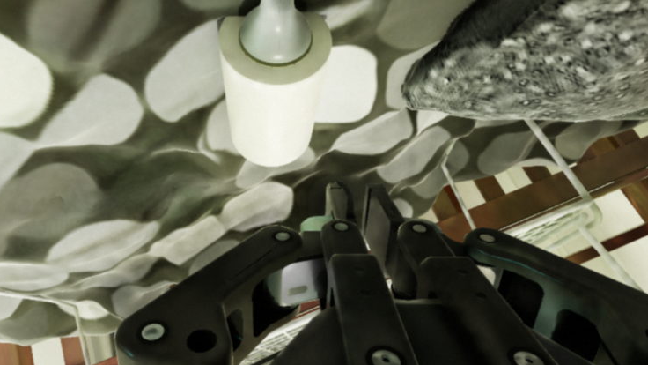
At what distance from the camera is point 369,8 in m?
0.253

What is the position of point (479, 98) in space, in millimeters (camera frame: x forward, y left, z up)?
(315, -113, 62)

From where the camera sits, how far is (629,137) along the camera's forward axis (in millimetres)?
853

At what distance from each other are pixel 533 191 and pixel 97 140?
2.480 ft

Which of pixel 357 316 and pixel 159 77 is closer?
pixel 357 316

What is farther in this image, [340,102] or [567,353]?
[340,102]

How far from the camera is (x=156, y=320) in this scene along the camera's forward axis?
8.2 cm

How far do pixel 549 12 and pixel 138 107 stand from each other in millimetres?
242

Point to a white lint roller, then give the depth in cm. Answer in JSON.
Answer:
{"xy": [292, 59], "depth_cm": 21.3}

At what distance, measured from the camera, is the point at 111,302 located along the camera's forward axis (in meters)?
0.519

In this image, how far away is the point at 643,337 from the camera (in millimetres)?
90

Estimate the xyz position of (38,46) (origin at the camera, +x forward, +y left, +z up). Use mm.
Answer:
(167, 124, 59)

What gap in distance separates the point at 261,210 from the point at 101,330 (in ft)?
1.123

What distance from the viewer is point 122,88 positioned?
22.6cm

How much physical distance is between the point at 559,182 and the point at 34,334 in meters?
0.909

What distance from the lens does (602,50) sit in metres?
0.248

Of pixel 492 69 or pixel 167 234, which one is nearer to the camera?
pixel 492 69

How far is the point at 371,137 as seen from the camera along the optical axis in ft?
1.379
